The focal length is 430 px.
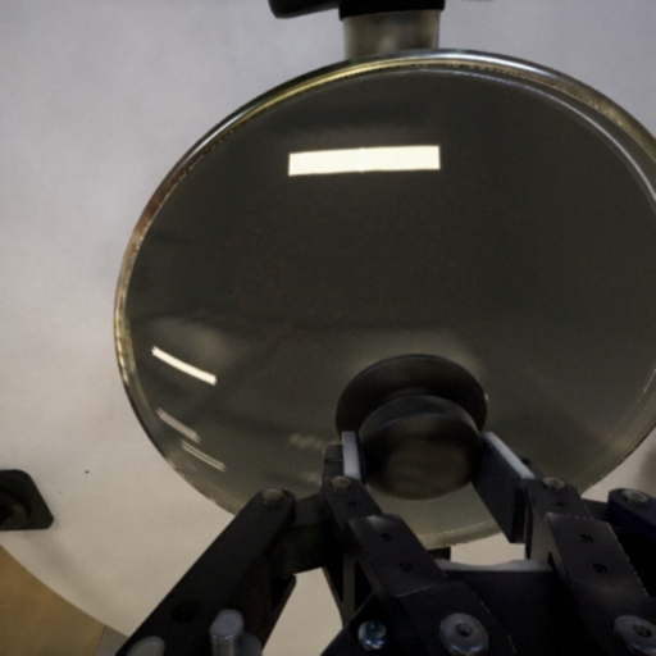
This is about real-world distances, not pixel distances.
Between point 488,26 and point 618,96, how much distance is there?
0.277 feet

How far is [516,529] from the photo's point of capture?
0.127 m

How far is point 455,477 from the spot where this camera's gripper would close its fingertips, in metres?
0.021

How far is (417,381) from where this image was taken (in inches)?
6.09

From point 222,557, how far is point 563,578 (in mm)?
67

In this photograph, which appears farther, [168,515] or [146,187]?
[168,515]

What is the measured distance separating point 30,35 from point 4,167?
7.6 centimetres

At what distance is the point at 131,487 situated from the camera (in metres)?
0.395

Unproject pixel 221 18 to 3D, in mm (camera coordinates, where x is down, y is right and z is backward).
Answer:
(-159, -55, -219)

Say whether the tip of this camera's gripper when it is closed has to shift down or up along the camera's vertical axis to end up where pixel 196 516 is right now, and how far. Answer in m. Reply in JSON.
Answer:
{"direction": "down", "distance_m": 0.136}

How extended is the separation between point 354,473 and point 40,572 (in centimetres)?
51.3

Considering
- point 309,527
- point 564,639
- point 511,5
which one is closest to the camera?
point 564,639

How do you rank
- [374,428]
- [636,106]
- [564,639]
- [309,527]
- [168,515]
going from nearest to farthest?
[564,639], [309,527], [374,428], [636,106], [168,515]

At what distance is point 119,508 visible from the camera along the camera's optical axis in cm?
41.0

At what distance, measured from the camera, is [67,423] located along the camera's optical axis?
1.167ft

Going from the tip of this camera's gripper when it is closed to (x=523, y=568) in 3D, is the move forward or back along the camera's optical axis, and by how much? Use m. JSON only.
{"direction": "back", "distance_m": 0.076}

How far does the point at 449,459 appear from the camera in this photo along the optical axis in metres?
0.143

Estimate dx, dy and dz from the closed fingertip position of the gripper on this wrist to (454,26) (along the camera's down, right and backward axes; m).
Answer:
(-0.206, 0.033, -0.056)

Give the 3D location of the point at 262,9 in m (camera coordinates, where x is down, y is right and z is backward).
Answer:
(-0.162, -0.034, -0.217)

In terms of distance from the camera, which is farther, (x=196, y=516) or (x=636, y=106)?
(x=196, y=516)

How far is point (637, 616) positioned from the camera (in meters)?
0.066

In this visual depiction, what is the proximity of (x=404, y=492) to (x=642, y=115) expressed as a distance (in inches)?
9.90

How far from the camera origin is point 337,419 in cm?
16.8

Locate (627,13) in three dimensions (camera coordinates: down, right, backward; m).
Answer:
(-0.161, 0.154, -0.218)

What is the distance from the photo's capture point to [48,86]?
234 millimetres

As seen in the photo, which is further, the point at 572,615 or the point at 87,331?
the point at 87,331

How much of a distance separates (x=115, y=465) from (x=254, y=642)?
0.358 m
